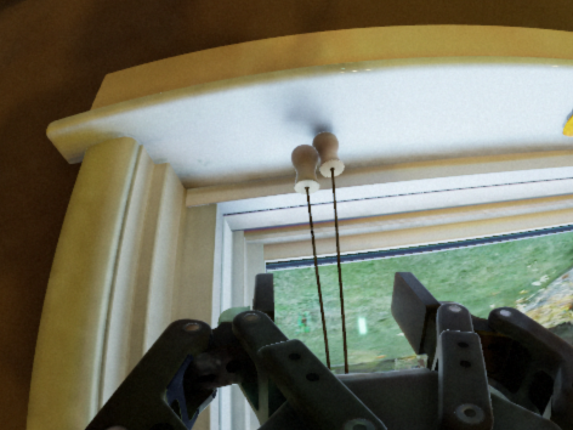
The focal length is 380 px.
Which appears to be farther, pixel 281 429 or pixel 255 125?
pixel 255 125

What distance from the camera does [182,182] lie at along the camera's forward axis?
0.297m

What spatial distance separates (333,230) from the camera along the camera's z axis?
12.63 inches

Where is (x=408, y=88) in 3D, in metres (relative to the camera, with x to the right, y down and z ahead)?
(0.078, -0.081, 0.227)

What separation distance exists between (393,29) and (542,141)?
0.508 feet

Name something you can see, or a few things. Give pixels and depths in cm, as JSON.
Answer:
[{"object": "blind pull cords", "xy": [307, 164], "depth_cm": 24.0}]

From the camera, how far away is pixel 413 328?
138mm

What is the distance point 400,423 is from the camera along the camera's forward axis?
0.073 m

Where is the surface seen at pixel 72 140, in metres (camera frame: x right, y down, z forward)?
(-0.156, -0.055, 0.245)

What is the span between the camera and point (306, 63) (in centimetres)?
25.3

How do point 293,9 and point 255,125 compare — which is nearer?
point 255,125

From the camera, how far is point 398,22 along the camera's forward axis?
0.310 metres

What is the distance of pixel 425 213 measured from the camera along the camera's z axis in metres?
0.311

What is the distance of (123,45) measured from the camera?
1.180 ft

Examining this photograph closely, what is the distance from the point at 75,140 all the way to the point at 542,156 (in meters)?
0.375

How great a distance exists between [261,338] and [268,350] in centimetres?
1.3

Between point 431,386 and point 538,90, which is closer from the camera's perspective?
point 431,386

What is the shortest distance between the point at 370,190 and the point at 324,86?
0.315 feet
